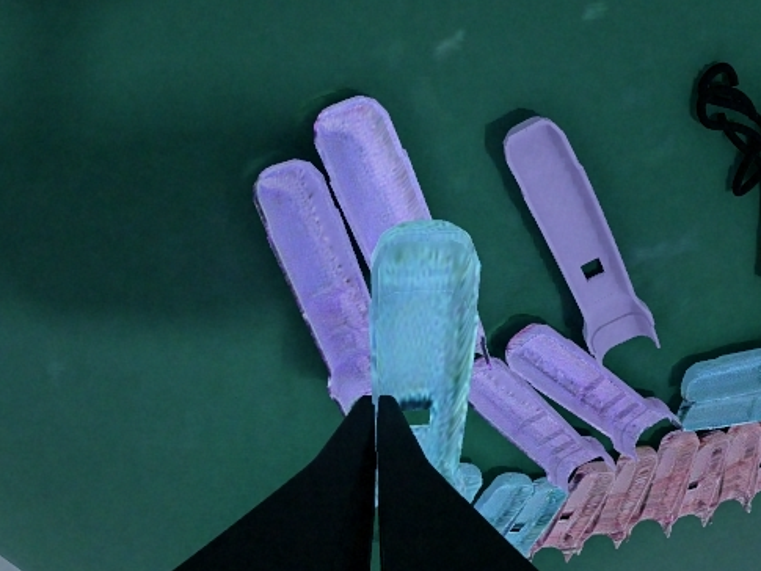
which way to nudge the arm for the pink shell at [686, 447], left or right Right
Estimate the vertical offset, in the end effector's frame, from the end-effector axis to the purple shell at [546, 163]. 4.7 cm up
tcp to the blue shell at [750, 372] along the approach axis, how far About 5.5 cm
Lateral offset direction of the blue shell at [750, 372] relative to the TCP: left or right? Right
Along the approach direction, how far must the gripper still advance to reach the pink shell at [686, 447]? About 6.2 cm
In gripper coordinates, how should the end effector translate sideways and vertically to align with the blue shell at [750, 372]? 15.1 cm right, 3.4 cm down
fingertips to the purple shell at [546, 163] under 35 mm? No
